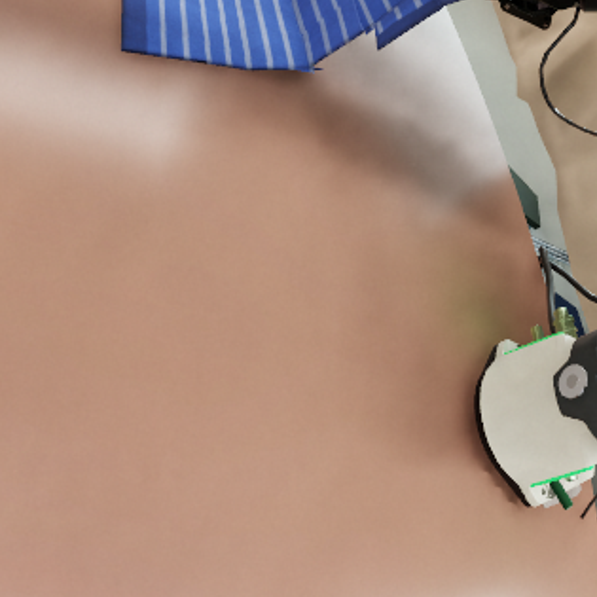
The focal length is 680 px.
> What's the distance from my viewpoint to the shirt seen at (239, 4)?
The shirt seen at (239, 4) appears at a camera distance of 0.758 m.
> How far apart are the surface at (323, 416) and the shirt seen at (239, 4) in real space, point to point?
From the surface at (323, 416) to the shirt seen at (239, 4) it is 0.496 m.
> what is distance of the surface at (59, 429) to the camera
From the viewpoint of this photo, the surface at (59, 429) is 0.427 m away.
> Does the surface at (285, 171) lie beyond 1 m of the camera?
no
> From the camera, how far is the surface at (18, 114)?
In camera coordinates, the surface at (18, 114) has a depth of 0.510 m.
> How far does the surface at (548, 33) lie from the point of view of this shot?
The distance from the camera to the surface at (548, 33) is 1.781 m.
> Along the viewing direction, how far away is the surface at (23, 402)?
The picture puts the surface at (23, 402) at a depth of 0.419 m.
> Estimate how far from the lens the surface at (323, 416) is.
The range from the camera to the surface at (323, 416) is 0.574 m.
